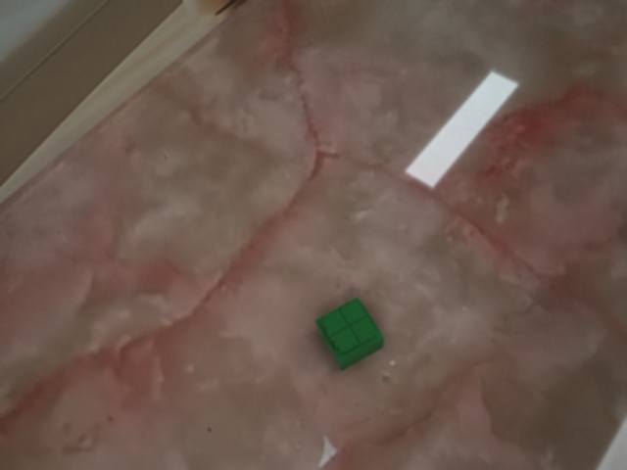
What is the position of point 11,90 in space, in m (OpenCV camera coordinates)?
(-0.208, -0.100, 0.420)

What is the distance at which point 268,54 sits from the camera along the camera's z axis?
1.754 ft

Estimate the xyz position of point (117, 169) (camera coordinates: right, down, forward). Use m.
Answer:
(-0.156, -0.052, 0.485)

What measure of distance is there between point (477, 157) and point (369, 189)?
3.40 inches

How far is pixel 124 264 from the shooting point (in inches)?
17.36

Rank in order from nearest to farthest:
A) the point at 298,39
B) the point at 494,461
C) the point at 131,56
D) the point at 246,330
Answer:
1. the point at 494,461
2. the point at 246,330
3. the point at 131,56
4. the point at 298,39

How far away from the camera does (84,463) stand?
37.4 cm

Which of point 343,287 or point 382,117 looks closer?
point 343,287

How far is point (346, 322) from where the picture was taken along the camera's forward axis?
38.0cm

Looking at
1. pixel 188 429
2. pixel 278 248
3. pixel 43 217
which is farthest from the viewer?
pixel 43 217

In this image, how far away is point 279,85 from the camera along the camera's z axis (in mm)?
515

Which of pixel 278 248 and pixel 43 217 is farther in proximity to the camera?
pixel 43 217

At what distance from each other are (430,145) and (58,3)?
281 mm

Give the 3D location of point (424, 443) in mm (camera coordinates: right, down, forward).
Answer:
(66, 124, 364)

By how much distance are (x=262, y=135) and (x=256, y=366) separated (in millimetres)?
191

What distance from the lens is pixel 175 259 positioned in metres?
0.440

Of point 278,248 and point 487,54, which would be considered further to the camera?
point 487,54

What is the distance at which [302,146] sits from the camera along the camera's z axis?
481 millimetres

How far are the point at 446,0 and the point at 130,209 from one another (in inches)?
13.14

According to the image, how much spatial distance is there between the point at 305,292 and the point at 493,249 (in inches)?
5.27

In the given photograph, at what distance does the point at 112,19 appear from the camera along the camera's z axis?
17.87 inches

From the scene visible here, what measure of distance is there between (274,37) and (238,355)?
0.964ft

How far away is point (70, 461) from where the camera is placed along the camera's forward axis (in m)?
0.375
